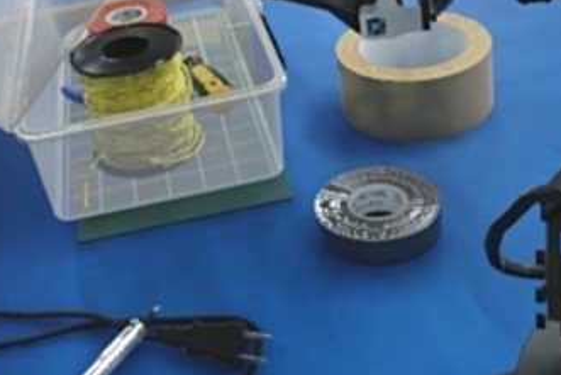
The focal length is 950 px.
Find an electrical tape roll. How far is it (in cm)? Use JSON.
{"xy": [407, 219], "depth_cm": 55.9}
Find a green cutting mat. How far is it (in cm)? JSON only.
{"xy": [249, 199], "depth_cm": 63.1}
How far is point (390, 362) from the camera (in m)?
0.489
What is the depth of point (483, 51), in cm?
66.4
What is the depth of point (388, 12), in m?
0.485
